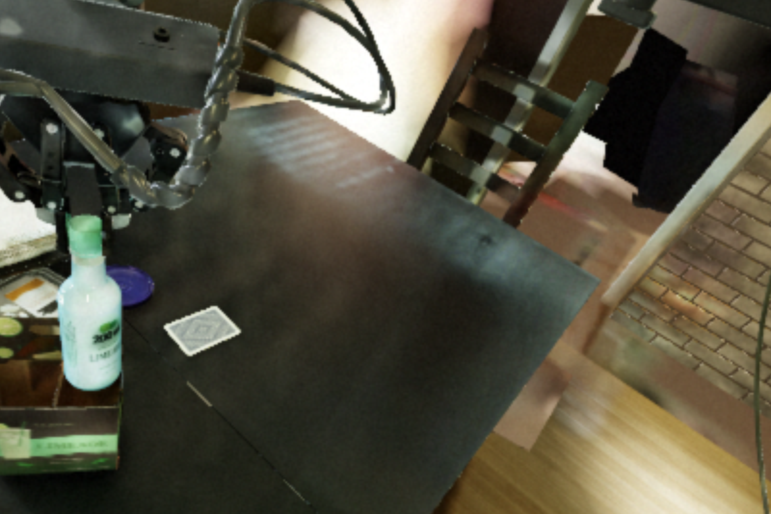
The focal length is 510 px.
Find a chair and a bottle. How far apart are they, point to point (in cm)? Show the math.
Chair: pixel (523, 197), depth ≈ 146.7 cm
Bottle: pixel (89, 289), depth ≈ 39.2 cm
Difference in the image plane ≈ 81.8 cm
Depth difference = 146.7 - 39.2 = 107.5 cm
Straight-line distance = sqrt(difference in the image plane^2 + depth difference^2) = sqrt(81.8^2 + 107.5^2) = 135.1 cm
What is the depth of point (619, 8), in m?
0.311
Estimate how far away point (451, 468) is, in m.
0.649
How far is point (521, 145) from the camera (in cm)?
145.6
